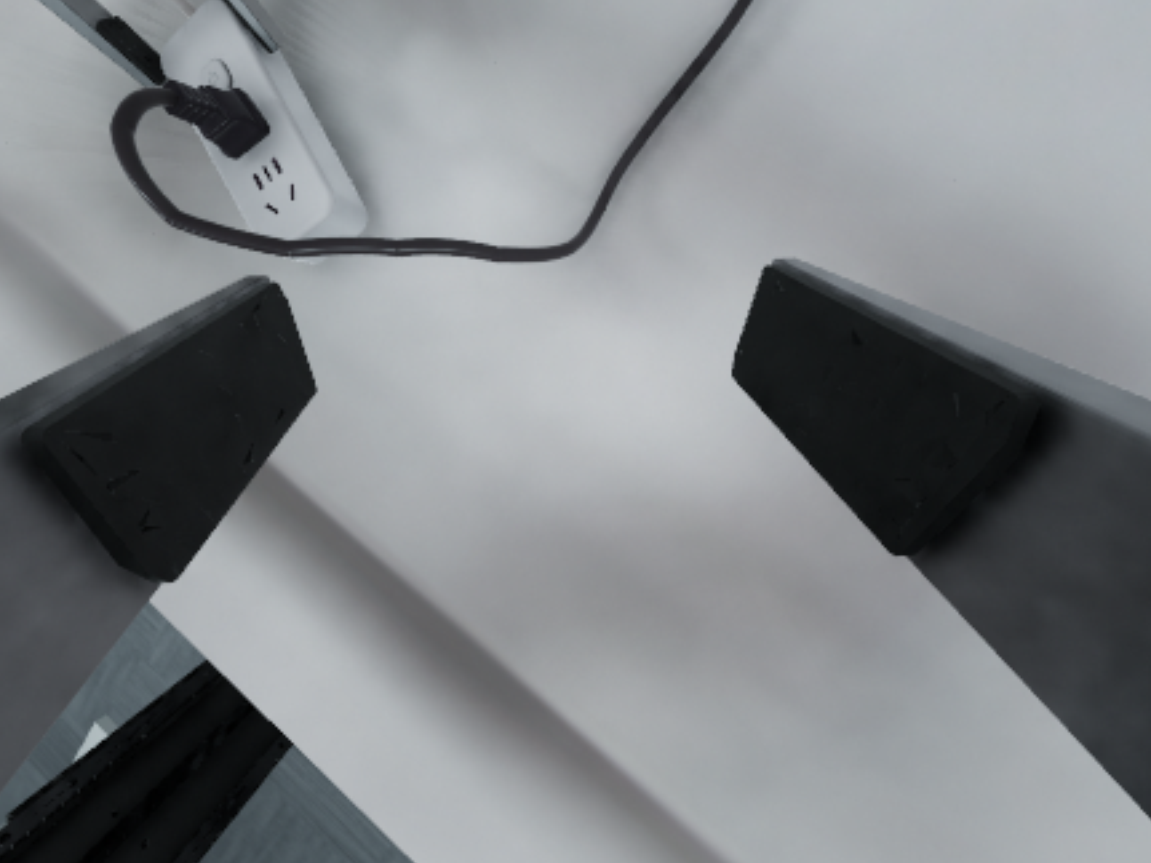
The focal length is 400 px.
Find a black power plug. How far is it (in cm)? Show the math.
Location: (241, 121)
Endpoints: (200, 130), (232, 88)
Apparent size = sqrt((232 - 200)**2 + (130 - 88)**2) = 53 px
Physical size ~ 2.4 cm
Distance = focal length * physical size / apparent size = 400 * 2.4 / 53 = 18.1 cm
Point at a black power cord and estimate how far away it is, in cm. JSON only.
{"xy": [164, 97], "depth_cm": 14.4}
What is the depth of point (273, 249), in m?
0.130
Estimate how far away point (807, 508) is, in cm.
19.3
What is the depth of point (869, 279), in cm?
17.7
